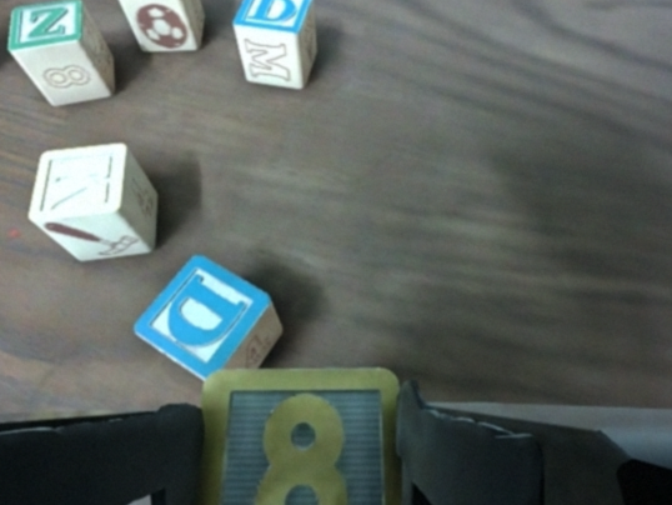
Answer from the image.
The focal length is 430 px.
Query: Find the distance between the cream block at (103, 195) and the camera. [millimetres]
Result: about 150 millimetres
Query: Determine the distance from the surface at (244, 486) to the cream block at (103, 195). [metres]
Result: about 0.12 metres
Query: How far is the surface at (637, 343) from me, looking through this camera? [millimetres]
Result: about 154 millimetres
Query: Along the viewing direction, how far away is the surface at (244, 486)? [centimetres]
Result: about 6 centimetres
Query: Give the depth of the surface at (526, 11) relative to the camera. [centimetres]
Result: about 24 centimetres
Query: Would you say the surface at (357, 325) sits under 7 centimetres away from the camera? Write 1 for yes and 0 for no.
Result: 0
